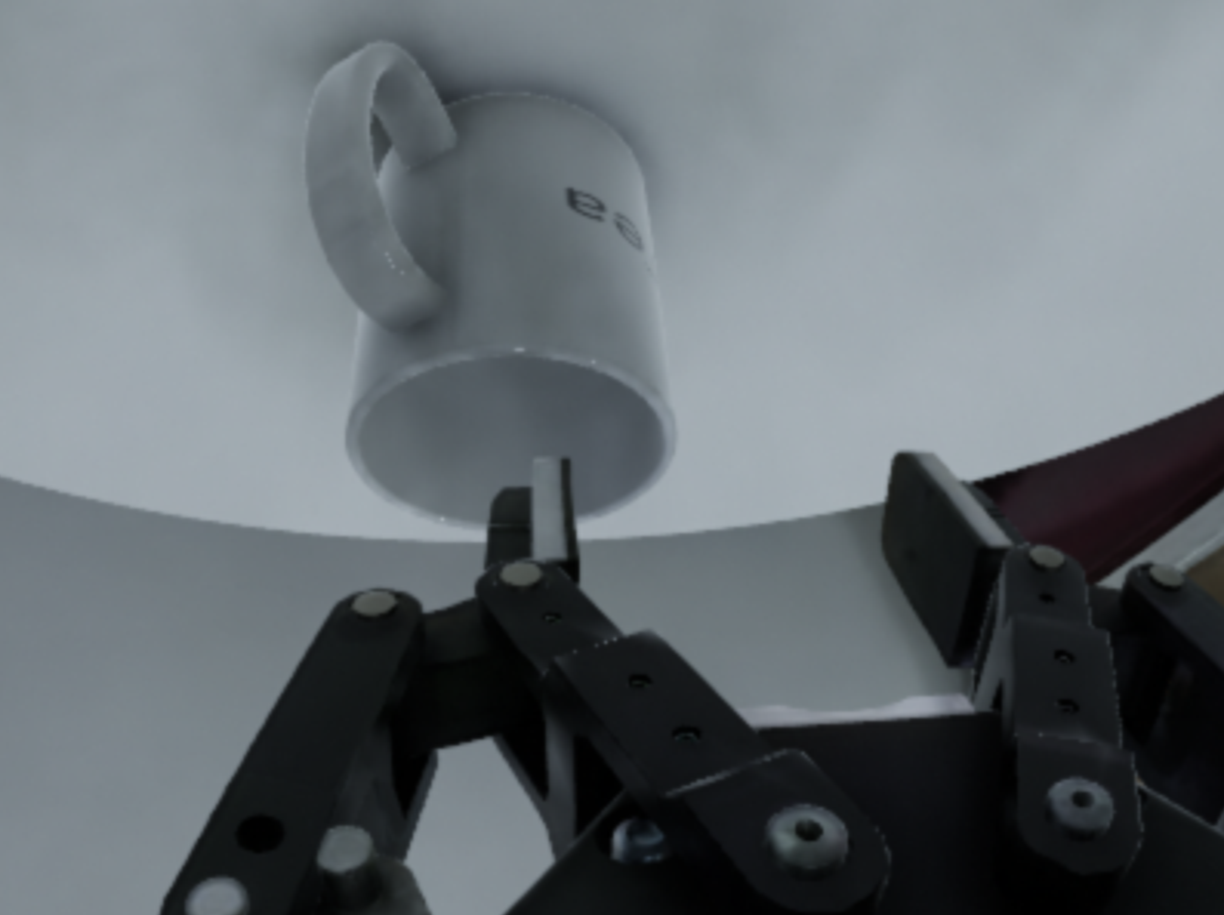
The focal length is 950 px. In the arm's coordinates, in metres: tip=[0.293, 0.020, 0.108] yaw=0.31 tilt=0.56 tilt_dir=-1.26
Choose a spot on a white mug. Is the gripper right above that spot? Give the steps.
White mug: pixel (488, 248)
Where the gripper would land: (653, 57)
Error right in the image: about -0.044 m
Error up in the image: about -0.008 m
Image right, in the arm's axes = (cos(yaw), sin(yaw)) = (cos(0.31), sin(0.31)) = (0.952, 0.305)
Image up, in the arm's axes = (-sin(yaw), cos(yaw)) = (-0.305, 0.952)
Move = error right * image right + error up * image up = -0.044 * (0.952, 0.305) + (-0.008) * (-0.305, 0.952) = (-0.039, -0.021) m
Goal = tip + move = (0.293, 0.020) + (-0.039, -0.021) = (0.254, -0.001) m
Length of the move = sqrt((-0.039)^2 + (-0.021)^2) = 0.044 m
Lined up (within 0.02 m)? 0.044 >= 0.02, so no
